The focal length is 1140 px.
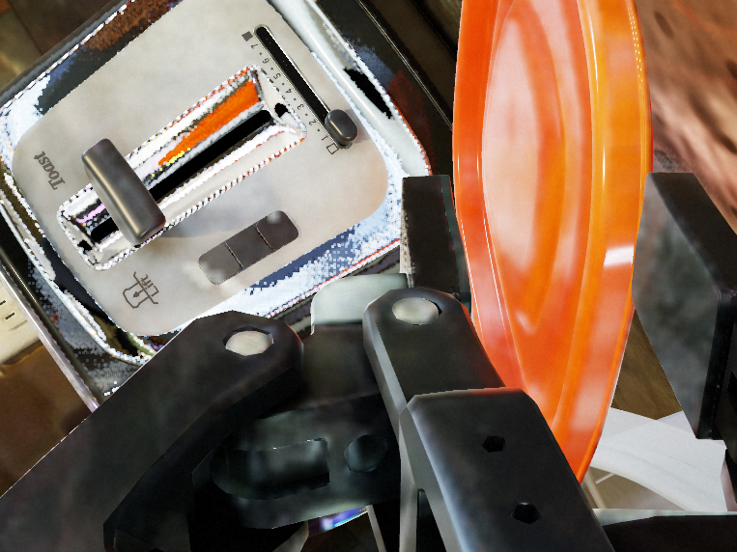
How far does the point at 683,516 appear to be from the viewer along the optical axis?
100 mm

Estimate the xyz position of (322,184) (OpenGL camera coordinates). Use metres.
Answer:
(-0.017, 0.033, -0.416)

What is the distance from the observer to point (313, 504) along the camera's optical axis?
0.411ft

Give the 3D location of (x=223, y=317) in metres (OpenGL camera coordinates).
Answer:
(-0.016, -0.004, -0.124)

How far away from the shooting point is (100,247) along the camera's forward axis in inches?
16.33

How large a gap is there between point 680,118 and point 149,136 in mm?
190

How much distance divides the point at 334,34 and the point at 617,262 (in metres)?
0.227

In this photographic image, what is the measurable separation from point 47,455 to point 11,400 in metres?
0.858

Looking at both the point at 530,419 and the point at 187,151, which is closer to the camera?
the point at 530,419

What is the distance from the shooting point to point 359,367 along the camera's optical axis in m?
0.126

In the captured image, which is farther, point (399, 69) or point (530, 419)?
point (399, 69)

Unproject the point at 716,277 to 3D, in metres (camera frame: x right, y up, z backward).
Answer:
(0.041, 0.000, -0.138)

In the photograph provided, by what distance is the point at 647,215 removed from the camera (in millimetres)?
166

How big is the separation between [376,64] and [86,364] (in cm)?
15.0

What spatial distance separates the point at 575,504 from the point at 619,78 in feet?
0.437

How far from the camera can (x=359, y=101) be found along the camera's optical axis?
0.420 metres

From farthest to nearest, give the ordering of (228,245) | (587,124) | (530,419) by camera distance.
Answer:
1. (228,245)
2. (587,124)
3. (530,419)

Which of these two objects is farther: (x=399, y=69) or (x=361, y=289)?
(x=399, y=69)

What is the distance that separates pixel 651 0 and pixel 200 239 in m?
0.182

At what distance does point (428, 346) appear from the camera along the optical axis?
0.118m

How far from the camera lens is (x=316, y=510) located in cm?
12.6

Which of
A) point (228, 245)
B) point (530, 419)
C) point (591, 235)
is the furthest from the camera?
point (228, 245)

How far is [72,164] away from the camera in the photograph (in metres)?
0.412
